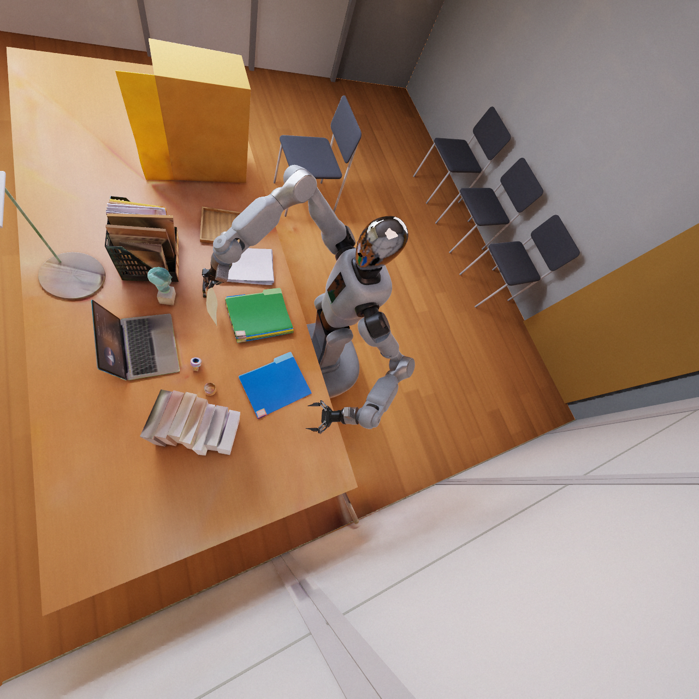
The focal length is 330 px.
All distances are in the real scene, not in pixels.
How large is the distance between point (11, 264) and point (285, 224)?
193.5 centimetres

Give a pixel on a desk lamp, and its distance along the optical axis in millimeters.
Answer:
[88,271], 1591 millimeters

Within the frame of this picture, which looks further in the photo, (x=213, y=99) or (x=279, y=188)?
(x=213, y=99)

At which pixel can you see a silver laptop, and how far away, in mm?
(158,349), 1566 mm

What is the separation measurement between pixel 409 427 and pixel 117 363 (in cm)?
202.8

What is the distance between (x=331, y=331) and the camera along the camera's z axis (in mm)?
1754

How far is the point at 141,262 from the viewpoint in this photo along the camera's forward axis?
1543mm

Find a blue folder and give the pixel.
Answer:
(274, 384)

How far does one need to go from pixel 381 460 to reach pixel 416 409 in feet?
1.729

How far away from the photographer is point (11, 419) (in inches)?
74.96

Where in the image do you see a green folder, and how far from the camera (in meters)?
(259,311), 1.783 meters

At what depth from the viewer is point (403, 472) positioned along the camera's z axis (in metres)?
2.530

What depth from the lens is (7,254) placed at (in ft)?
7.243

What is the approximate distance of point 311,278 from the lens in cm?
289.7

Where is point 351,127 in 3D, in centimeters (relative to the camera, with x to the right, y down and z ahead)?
(1.9, -170.8, 255.1)

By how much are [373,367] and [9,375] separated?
236.6cm

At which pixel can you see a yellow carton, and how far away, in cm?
(185, 117), 163.5 cm

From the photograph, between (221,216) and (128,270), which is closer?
(128,270)

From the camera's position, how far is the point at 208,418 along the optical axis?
131.1cm

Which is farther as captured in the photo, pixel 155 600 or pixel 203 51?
pixel 155 600

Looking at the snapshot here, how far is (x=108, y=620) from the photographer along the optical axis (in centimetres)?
173.4

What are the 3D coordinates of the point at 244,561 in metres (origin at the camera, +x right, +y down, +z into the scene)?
(-0.635, 1.284, 2.013)
